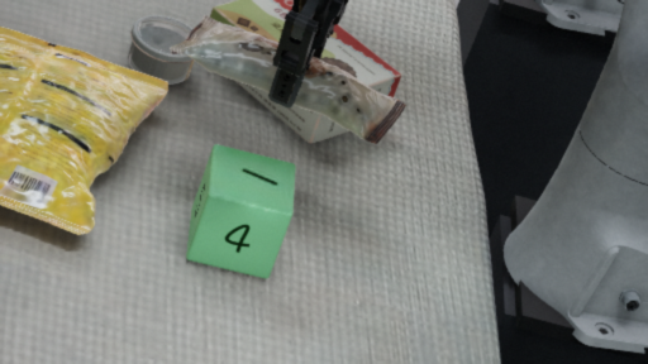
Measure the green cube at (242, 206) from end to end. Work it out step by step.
True span ~ 9.6 cm
Edge pixels: (227, 269), (256, 154)
Span in the image = sqrt((256 - 227)**2 + (269 - 154)**2) = 119 px
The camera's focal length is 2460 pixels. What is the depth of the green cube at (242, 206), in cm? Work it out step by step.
Depth = focal length * true span / span in the image = 2460 * 9.6 / 119 = 198.5 cm
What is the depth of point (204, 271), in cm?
194.9
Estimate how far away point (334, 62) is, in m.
2.159
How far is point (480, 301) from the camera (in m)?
2.029
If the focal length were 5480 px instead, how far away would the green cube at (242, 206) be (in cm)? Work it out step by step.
Depth = focal length * true span / span in the image = 5480 * 9.6 / 119 = 442.1 cm
